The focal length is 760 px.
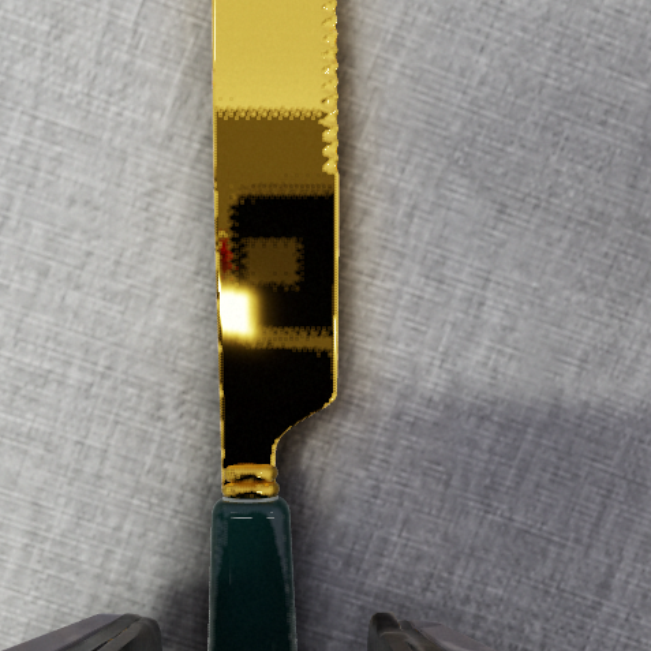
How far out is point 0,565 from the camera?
0.104 meters

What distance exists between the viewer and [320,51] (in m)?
0.102

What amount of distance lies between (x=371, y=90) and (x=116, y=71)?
1.37 inches

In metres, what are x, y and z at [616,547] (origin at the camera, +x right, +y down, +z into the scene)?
(0.042, 0.033, 0.109)

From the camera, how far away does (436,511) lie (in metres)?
0.108

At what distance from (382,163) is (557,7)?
0.031 meters

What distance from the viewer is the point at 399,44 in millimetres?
109

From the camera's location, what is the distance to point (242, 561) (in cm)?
9.5

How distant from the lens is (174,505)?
10.6 cm

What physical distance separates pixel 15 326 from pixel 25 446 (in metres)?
0.017

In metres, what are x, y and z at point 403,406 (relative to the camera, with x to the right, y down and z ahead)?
(0.011, 0.012, 0.108)

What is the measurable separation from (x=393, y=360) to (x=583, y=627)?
0.048 m

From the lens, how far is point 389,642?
79 millimetres

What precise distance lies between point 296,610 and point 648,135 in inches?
3.28

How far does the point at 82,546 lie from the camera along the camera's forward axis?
105mm

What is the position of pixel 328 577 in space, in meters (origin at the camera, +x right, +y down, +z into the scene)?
(0.000, 0.037, 0.107)

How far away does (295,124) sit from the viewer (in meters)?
0.101
